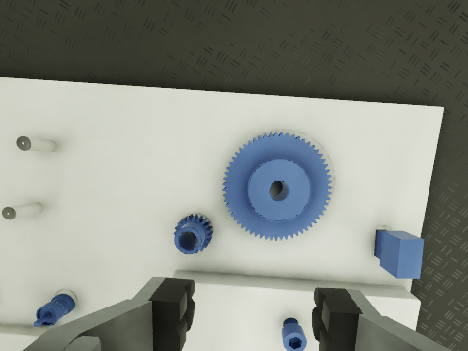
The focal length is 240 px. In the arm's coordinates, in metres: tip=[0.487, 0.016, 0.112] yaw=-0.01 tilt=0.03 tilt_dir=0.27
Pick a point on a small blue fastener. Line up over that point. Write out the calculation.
Small blue fastener: at (294, 332)
Going straight down, the gripper lands at: (251, 243)
Gap right in the image ≈ 0.025 m
Gap up in the image ≈ -0.040 m
Image right, in the arm's axes = (cos(yaw), sin(yaw)) = (cos(-0.01), sin(-0.01)) = (1.000, -0.010)
Image up, in the arm's axes = (-sin(yaw), cos(yaw)) = (0.010, 1.000)
Move = gap right · image right + gap up · image up = 0.025 · (1.000, -0.010) + (-0.040) · (0.010, 1.000) = (0.025, -0.040) m
New position = tip + move = (0.487, 0.016) + (0.025, -0.040) = (0.512, -0.024) m
Distance to move = √(0.025² + (-0.040)²) = 0.047 m
Lined up before moving (within 0.02 m)? 0.047 ≥ 0.02, so no
